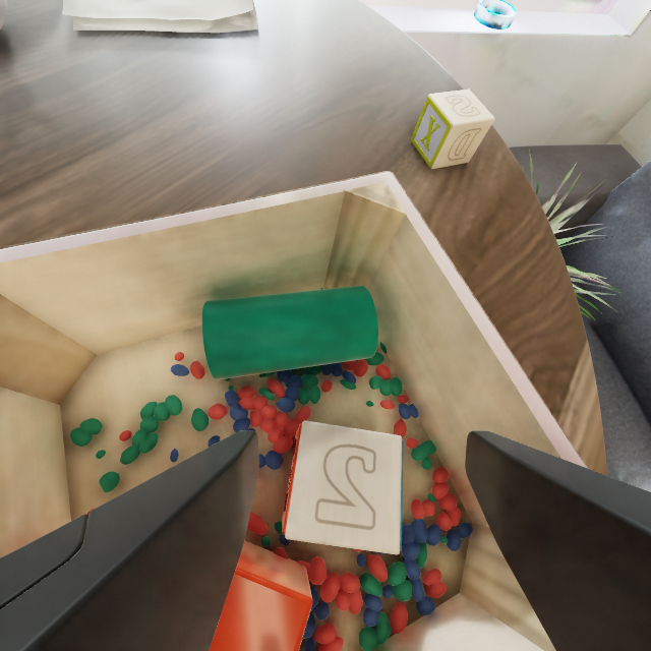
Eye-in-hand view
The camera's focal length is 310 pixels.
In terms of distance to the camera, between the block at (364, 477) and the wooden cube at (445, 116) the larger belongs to the wooden cube.
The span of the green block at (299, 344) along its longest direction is 5.9cm.
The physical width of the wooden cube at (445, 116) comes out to 4.0cm.
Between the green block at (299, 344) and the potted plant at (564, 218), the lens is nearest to the green block.
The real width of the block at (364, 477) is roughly 3.2cm.
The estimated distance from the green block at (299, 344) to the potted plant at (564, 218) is 88.4cm.
